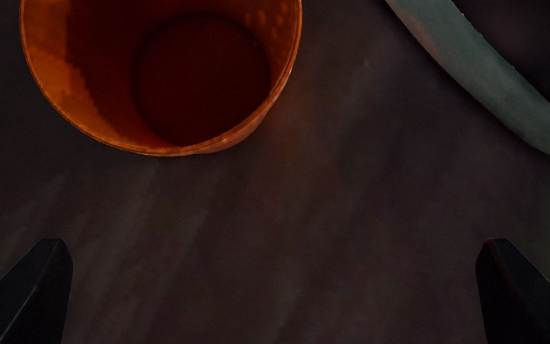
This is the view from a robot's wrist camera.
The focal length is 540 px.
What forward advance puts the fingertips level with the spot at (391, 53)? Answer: Approx. 131 mm.
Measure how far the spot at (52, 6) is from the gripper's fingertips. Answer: Approx. 104 mm.
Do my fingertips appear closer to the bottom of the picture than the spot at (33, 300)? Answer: No.
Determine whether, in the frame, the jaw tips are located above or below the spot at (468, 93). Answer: Below.
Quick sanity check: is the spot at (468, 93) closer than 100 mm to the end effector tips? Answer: No.
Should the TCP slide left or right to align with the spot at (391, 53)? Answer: Right.
